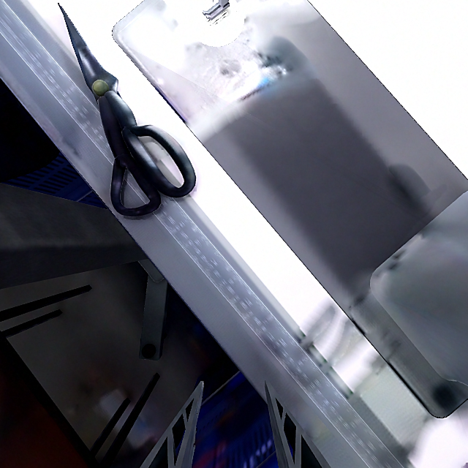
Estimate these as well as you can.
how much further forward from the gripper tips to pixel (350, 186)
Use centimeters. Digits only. 11.5
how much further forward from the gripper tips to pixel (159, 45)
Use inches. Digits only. 6.5
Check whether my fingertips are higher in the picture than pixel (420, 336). nope
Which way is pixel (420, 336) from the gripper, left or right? right
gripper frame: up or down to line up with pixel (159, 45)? up
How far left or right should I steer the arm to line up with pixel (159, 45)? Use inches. left: 3.1
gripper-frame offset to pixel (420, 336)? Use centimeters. right: 17.4, down: 3.2 and forward: 6.1
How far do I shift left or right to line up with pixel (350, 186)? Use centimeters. right: 11.8
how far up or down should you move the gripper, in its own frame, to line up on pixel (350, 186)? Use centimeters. up: 10.1
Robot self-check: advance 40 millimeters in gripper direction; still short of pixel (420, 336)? yep
